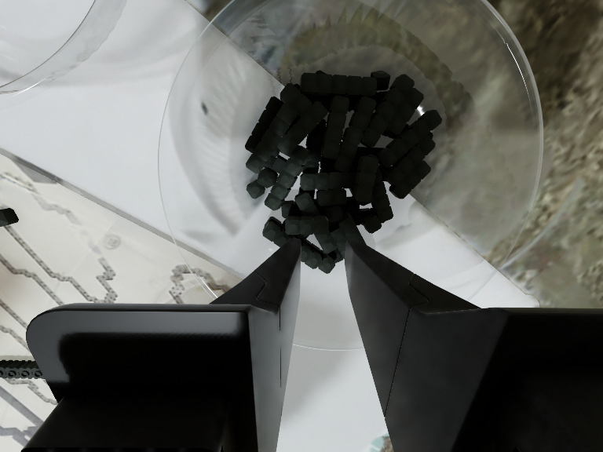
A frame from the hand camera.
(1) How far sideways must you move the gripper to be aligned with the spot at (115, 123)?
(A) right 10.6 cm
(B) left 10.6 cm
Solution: B
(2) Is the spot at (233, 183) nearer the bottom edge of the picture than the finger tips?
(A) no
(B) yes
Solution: A
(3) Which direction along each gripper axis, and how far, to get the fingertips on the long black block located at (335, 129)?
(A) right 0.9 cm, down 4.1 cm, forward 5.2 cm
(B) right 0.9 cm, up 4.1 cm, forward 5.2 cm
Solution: B
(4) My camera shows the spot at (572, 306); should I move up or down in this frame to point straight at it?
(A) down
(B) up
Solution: A
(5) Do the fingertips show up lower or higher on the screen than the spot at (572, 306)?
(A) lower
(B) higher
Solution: B
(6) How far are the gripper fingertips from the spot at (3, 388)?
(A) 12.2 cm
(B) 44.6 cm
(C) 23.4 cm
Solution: C
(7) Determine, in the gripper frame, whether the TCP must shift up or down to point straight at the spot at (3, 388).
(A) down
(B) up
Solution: A
